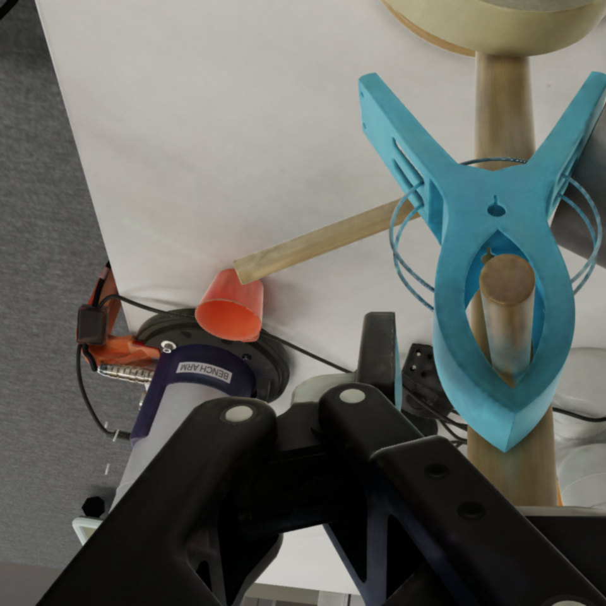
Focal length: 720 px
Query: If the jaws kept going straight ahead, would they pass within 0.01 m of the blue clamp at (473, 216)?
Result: no
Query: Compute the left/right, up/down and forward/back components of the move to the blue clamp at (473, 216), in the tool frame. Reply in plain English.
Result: You'd move 0.008 m to the left, 0.024 m up and 0.028 m forward.
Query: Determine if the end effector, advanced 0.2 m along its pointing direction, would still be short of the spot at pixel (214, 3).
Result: yes
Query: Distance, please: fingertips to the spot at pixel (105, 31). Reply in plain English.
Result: Close to 0.409 m.
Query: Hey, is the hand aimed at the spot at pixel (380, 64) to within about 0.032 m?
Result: no
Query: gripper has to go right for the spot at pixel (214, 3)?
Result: no
